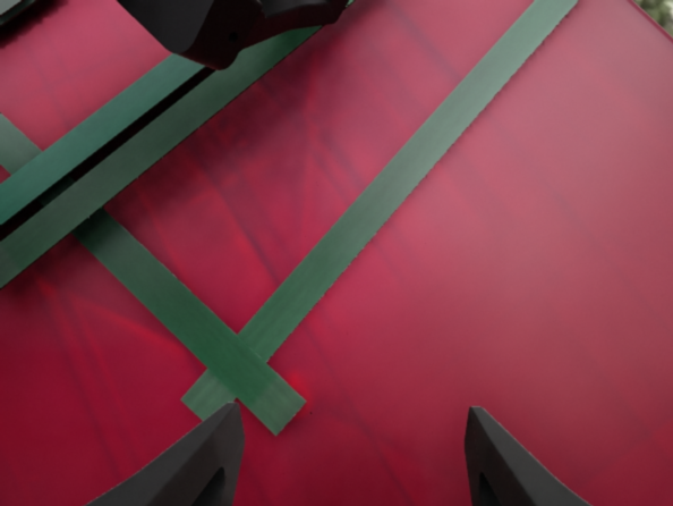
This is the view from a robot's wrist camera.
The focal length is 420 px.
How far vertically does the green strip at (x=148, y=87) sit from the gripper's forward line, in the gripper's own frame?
7.3 centimetres up
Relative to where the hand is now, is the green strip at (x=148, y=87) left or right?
left
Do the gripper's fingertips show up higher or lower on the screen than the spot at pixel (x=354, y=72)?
lower
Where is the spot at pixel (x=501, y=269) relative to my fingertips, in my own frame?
5.4 centimetres right, 1.2 centimetres up, 6.6 centimetres forward
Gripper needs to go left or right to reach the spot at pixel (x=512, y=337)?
right
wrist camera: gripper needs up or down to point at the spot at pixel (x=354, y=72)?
up
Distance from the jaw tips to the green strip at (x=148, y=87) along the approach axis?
11.5 centimetres
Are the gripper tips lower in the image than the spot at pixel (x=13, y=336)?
yes
